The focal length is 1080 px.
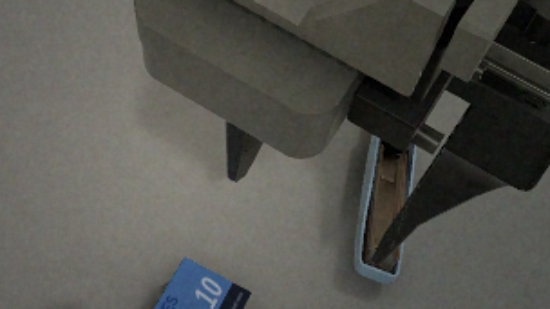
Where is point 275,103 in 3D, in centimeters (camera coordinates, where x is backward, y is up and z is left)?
(-18.6, 0.9, 0.0)

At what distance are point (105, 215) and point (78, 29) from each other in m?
0.112

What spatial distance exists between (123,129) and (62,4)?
8.2cm

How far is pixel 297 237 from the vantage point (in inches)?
17.78

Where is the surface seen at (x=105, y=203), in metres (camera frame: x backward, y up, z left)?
(-0.428, -0.019, 0.067)

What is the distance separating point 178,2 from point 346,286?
267 mm

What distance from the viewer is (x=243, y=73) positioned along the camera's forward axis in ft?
0.613

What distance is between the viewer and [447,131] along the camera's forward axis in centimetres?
53.6

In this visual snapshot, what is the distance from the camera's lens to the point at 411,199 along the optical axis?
11.91 inches

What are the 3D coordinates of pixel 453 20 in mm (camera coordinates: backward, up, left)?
(-174, 21, -28)

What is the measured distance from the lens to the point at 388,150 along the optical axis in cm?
49.8

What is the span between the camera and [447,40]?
17.3 centimetres

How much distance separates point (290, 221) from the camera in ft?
1.498

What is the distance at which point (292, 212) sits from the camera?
0.461m

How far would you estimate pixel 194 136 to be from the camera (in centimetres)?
47.3
